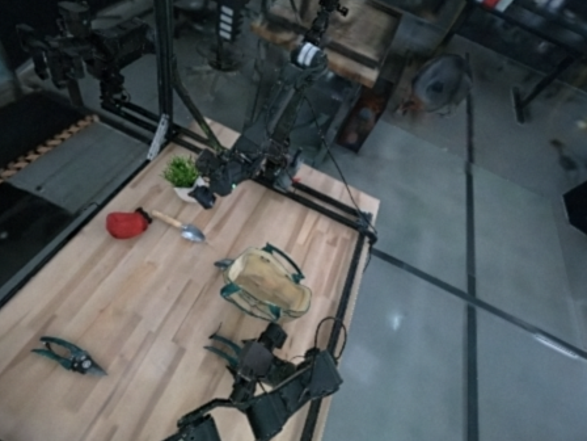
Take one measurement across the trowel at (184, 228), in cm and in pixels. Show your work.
Actual size ≈ 17.2 cm
Opposite edges: (152, 212), (205, 239)
Size in pixels = √((205 − 152)² + (239 − 212)²) = 59 px
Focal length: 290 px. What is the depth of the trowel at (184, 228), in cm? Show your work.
Depth = focal length × actual size / size in pixels = 290 × 17.2 / 59 = 84.5 cm
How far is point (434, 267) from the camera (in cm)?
212.5
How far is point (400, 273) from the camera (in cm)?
202.5
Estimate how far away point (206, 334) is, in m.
0.705
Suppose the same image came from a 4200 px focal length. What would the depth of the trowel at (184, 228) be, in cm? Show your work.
Depth = focal length × actual size / size in pixels = 4200 × 17.2 / 59 = 1224.4 cm
